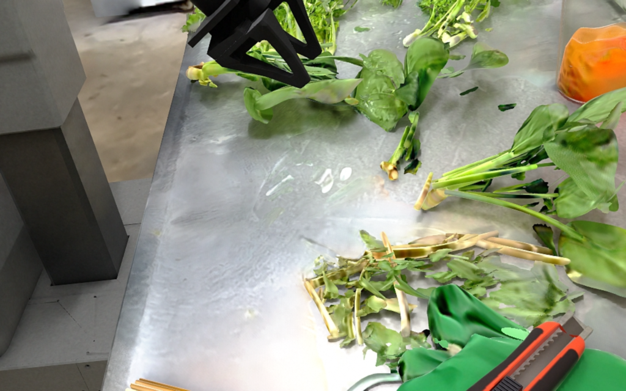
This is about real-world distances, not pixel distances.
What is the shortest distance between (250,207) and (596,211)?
31.9cm

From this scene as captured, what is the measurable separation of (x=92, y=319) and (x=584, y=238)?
2.850ft

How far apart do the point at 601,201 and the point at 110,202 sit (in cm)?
94.4

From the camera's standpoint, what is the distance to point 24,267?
49.04 inches

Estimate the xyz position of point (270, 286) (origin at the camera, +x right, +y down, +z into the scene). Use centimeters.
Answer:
(-3.6, 7.7, 60.5)

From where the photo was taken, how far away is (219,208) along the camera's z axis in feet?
2.309

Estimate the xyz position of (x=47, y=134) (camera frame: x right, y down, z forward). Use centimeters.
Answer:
(-40.5, -9.4, 109.1)

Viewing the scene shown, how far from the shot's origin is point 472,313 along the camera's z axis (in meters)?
0.530

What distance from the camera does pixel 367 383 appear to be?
50.5 cm

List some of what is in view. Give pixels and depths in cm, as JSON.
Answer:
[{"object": "tan plant stalk", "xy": [400, 252], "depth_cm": 59.5}, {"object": "spinach plant", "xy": [575, 140], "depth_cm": 56.4}]

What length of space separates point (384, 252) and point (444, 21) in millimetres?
456

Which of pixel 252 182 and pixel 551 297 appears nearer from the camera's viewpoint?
pixel 551 297

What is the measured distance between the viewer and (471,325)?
52.4 centimetres

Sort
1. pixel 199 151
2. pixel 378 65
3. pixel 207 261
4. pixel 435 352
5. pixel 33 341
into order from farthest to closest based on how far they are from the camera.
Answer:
pixel 33 341, pixel 378 65, pixel 199 151, pixel 207 261, pixel 435 352

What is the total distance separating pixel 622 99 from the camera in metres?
0.609

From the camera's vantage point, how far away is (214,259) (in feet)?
2.109

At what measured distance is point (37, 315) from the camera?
3.987 ft

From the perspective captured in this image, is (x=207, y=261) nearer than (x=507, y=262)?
No
